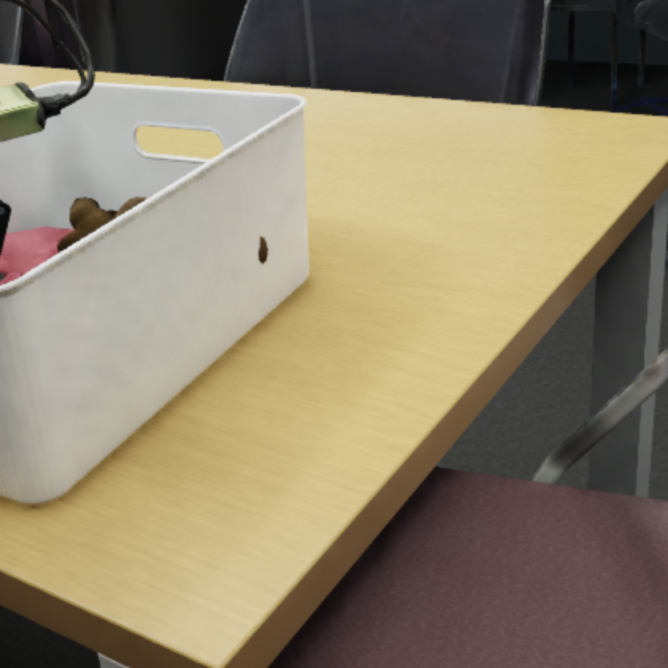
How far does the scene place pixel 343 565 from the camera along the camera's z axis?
0.63m

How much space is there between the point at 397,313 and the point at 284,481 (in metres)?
0.23

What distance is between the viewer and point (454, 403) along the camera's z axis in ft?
2.38

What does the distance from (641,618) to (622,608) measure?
17mm

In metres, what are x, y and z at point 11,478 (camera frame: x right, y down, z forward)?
(-0.201, 0.090, 0.646)

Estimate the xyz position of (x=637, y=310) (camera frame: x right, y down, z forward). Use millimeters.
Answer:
(360, -29, 1272)

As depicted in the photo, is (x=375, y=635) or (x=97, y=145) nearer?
(x=375, y=635)

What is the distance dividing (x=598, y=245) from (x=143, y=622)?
0.56 meters

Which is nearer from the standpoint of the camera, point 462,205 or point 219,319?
point 219,319

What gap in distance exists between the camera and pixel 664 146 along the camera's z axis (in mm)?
1128

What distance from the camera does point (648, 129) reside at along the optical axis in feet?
3.87

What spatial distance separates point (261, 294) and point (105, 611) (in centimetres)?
33.1

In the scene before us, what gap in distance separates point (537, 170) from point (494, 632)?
0.48m

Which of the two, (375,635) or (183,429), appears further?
(375,635)

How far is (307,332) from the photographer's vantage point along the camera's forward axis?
2.724 feet

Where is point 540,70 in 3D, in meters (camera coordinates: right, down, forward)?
(0.258, -0.330, 1.320)

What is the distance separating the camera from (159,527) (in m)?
0.63

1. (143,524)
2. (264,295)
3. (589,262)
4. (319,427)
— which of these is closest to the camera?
(143,524)

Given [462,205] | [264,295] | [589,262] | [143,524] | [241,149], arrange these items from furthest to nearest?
[462,205]
[589,262]
[264,295]
[241,149]
[143,524]

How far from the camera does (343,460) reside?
67.6cm

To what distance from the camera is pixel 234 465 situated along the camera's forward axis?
68.0cm

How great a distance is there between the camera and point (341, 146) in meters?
1.22

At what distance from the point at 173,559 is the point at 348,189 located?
1.892 feet
